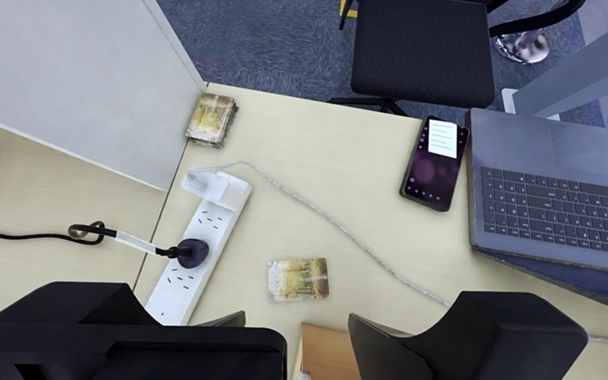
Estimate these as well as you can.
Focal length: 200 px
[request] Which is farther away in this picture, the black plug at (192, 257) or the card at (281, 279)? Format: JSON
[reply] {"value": "card"}
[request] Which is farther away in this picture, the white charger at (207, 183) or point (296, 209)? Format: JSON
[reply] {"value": "point (296, 209)"}
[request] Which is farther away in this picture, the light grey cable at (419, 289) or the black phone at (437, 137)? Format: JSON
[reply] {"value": "black phone"}
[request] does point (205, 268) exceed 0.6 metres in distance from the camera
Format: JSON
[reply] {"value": false}
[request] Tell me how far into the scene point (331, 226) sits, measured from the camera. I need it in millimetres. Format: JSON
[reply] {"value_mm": 311}
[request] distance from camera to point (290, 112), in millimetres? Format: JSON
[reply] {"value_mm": 362}
